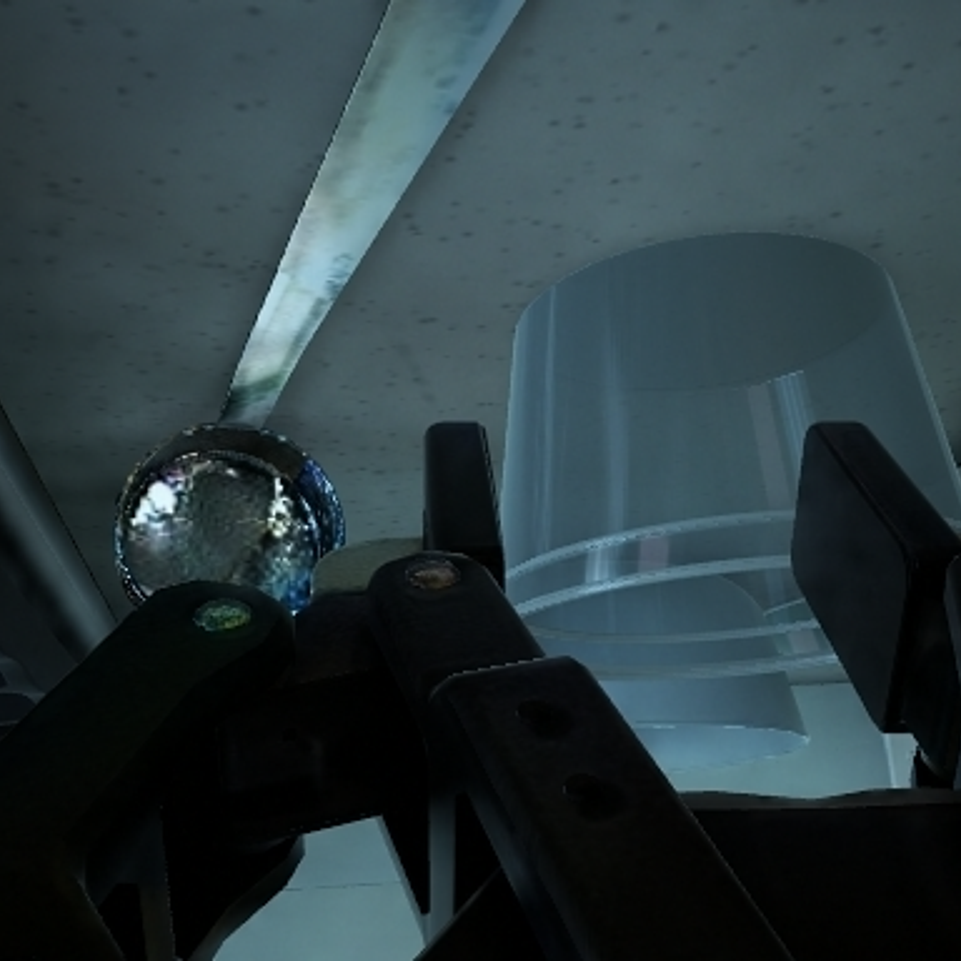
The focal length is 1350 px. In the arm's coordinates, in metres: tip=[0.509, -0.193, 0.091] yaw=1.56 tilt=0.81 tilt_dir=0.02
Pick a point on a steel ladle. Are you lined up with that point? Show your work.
Steel ladle: at (176, 534)
Spot straight below the gripper: above the image
Error right in the image: about -0.086 m
Error up in the image: about -0.183 m
Image right, in the arm's axes = (cos(yaw), sin(yaw)) = (cos(1.56), sin(1.56)) = (0.011, 1.000)
Image up, in the arm's axes = (-sin(yaw), cos(yaw)) = (-1.000, 0.011)
Move = error right * image right + error up * image up = -0.086 * (0.011, 1.000) + (-0.183) * (-1.000, 0.011) = (0.182, -0.088) m
New position = tip + move = (0.509, -0.193) + (0.182, -0.088) = (0.691, -0.281) m
Distance to move = sqrt(0.182^2 + (-0.088)^2) = 0.202 m
Lined up (within 0.02 m)? 0.202 >= 0.02, so no
